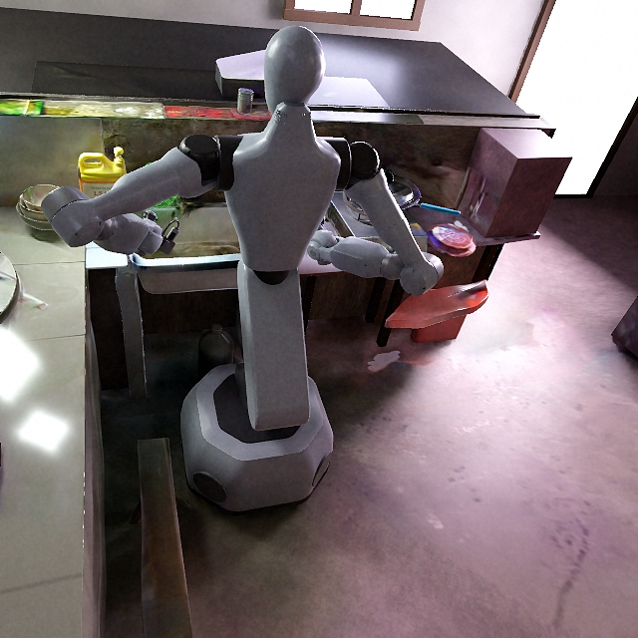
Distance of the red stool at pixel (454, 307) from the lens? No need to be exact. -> 248 cm
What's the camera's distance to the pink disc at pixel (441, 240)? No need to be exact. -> 226 cm
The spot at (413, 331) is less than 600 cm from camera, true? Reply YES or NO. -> YES
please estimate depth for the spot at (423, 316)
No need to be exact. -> 243 cm
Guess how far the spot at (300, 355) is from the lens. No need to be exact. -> 168 cm
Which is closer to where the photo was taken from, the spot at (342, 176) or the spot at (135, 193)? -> the spot at (135, 193)
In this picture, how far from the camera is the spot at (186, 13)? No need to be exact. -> 273 cm
